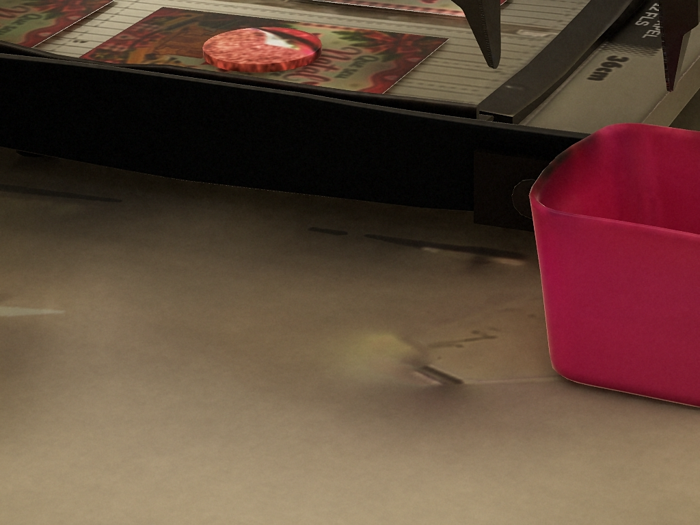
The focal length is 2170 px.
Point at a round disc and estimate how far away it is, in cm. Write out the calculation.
Position in the image: (238, 58)
Endpoints: (203, 49), (321, 49)
Size in the image = 321 − 203 = 118 px
Actual size ≈ 5.3 cm
Depth = focal length × actual size ÷ size in the image = 2170 × 5.3 ÷ 118 = 97.5 cm
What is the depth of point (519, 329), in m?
0.80
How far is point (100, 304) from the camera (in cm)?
82.8
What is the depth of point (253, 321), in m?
0.81
